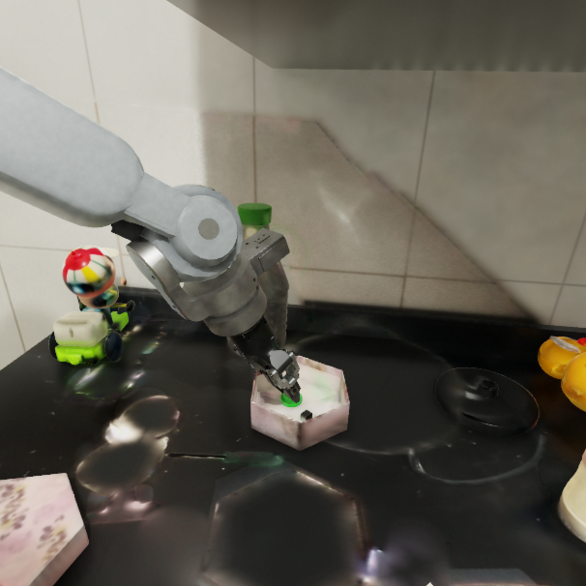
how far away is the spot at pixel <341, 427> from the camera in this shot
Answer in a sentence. It's 53 centimeters away.
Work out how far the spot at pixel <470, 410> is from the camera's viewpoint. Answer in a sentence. The depth is 56 centimeters.
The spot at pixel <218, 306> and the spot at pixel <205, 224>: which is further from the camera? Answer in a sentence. The spot at pixel <218, 306> is the more distant one.
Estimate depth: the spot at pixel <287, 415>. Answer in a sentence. It's 56 centimeters away.
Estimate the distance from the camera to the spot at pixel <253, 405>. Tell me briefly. Somewhere near 52 centimeters.
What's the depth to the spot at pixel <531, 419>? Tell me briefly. Approximately 55 centimeters.
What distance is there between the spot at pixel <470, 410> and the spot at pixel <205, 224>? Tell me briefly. Around 45 centimeters.
